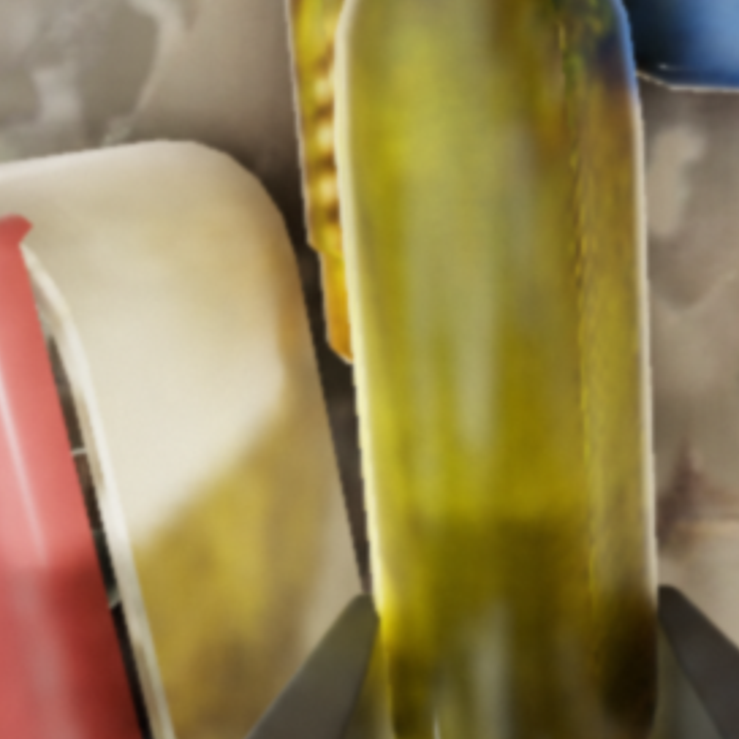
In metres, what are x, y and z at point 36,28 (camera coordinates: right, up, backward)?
(-0.039, 0.040, -0.134)

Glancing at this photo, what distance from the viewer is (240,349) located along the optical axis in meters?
0.114

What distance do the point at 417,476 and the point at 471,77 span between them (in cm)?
3.2

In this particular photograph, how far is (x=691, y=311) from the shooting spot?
11.5 centimetres

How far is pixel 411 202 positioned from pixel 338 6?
0.106 ft

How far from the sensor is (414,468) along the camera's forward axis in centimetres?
9.3

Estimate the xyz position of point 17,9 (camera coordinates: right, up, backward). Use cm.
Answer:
(-4.1, 4.2, -13.4)

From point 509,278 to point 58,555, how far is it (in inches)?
1.63

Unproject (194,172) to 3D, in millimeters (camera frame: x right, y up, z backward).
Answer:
(-18, 20, -117)

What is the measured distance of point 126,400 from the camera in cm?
9.7

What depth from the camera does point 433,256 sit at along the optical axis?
3.39 inches

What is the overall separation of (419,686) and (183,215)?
0.047m

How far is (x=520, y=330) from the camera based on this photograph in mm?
86

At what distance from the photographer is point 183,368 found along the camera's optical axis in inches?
4.12

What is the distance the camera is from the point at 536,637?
0.095 meters

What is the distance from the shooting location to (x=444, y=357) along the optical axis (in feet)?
0.291
